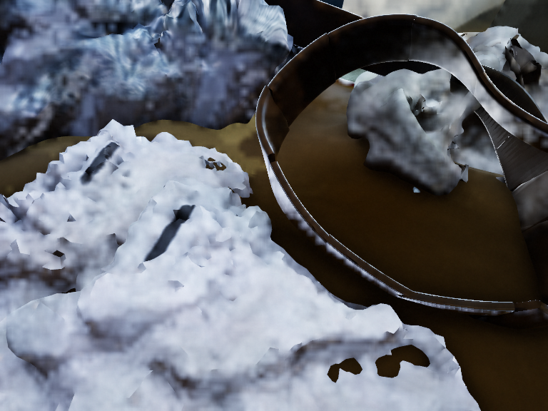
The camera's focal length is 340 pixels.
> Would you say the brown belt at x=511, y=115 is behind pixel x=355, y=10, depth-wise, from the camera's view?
nope
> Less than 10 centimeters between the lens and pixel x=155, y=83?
nope
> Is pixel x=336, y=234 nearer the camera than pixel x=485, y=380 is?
nope
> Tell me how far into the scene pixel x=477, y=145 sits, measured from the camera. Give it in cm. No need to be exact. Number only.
26
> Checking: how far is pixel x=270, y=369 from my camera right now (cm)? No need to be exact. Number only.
11
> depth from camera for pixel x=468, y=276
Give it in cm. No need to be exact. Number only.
15
